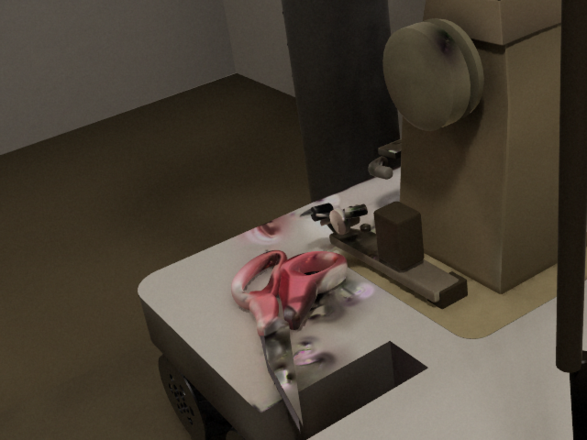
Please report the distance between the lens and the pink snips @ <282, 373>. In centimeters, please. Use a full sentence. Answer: The camera depth at the pink snips @ <282, 373> is 59 centimeters.
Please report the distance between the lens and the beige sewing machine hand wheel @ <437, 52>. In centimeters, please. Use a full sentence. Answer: The camera depth at the beige sewing machine hand wheel @ <437, 52> is 56 centimeters.
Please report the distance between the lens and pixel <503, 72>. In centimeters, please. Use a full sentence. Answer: The camera depth at pixel <503, 72> is 58 centimeters.
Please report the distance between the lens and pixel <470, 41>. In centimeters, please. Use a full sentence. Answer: The camera depth at pixel <470, 41> is 58 centimeters.
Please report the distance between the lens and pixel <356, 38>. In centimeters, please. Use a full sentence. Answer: The camera depth at pixel <356, 38> is 124 centimeters.
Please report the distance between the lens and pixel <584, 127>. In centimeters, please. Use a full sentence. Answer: The camera depth at pixel <584, 127> is 30 centimeters.
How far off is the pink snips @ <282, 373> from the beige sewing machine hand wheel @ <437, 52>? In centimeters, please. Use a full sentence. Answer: The vector from the beige sewing machine hand wheel @ <437, 52> to the pink snips @ <282, 373> has a length of 24 centimeters.
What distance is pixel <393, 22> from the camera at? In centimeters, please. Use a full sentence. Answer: Pixel <393, 22> appears at a camera distance of 250 centimeters.
